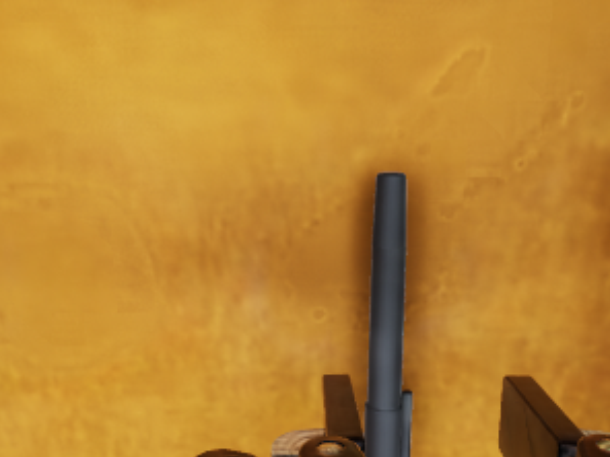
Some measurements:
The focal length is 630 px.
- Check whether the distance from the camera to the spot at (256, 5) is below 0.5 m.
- yes
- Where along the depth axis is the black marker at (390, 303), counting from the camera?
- In camera coordinates, the black marker at (390, 303) has a depth of 0.215 m.
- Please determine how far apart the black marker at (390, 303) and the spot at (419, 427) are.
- From the black marker at (390, 303) to the spot at (419, 427) it is 0.059 m.
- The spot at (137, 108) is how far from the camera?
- The distance from the camera to the spot at (137, 108) is 0.217 m.
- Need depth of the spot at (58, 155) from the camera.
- From where the picture was taken, the spot at (58, 155) is about 0.218 m away.
